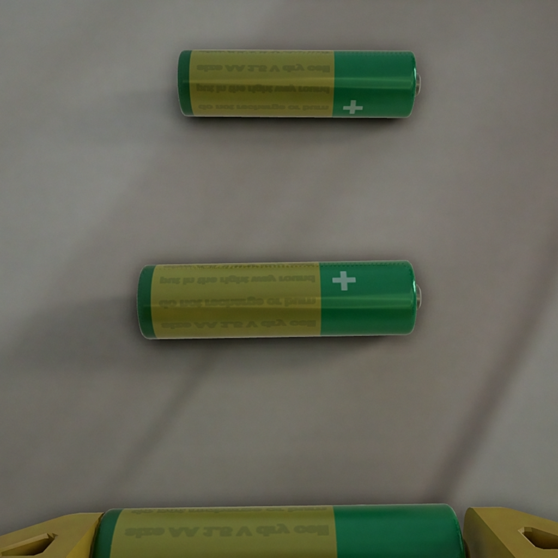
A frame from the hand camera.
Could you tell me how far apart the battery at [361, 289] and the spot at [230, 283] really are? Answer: 2.3 cm
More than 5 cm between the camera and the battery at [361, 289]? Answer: yes
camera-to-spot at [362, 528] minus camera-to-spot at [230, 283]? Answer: -2.7 cm
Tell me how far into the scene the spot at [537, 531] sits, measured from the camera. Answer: 8.0 cm
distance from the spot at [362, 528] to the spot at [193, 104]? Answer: 8.9 cm
